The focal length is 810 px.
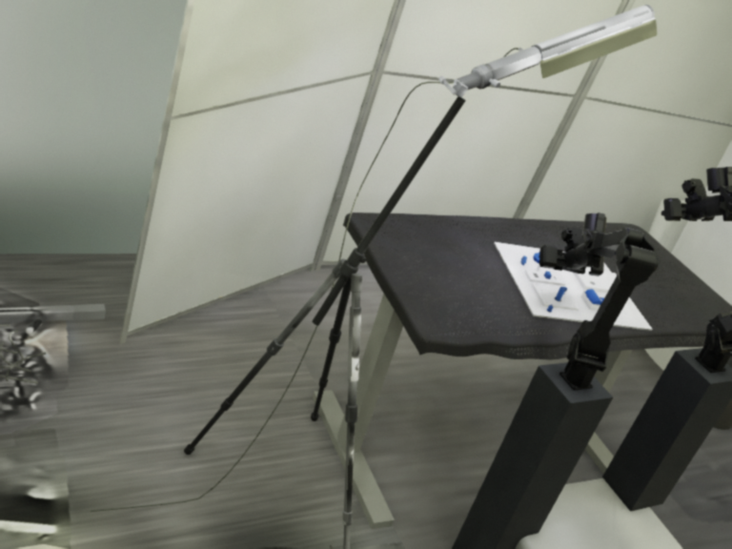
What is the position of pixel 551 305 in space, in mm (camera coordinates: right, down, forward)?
(520, 87, 2268)

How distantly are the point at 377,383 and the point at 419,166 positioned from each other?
2.735ft

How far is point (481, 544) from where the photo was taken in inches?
90.12

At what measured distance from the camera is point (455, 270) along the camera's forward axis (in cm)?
234.9

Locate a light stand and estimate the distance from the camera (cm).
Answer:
(633, 29), 198.9 cm

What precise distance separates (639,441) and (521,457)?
0.51 meters

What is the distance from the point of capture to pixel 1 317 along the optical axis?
276.3cm

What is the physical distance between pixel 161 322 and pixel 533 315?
1.40m

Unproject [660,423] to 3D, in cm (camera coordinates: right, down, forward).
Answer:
(85.4, 43.3, 234.7)

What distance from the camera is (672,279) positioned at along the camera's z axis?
2.67m

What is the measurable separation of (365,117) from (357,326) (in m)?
1.34

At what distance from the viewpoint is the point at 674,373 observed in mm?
2297

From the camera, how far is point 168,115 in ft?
7.59

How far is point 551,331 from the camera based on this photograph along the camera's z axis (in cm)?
221.5

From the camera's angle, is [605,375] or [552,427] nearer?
[552,427]

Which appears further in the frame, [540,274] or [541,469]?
[540,274]

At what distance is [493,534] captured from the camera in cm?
224.0

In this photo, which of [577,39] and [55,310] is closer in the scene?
[577,39]
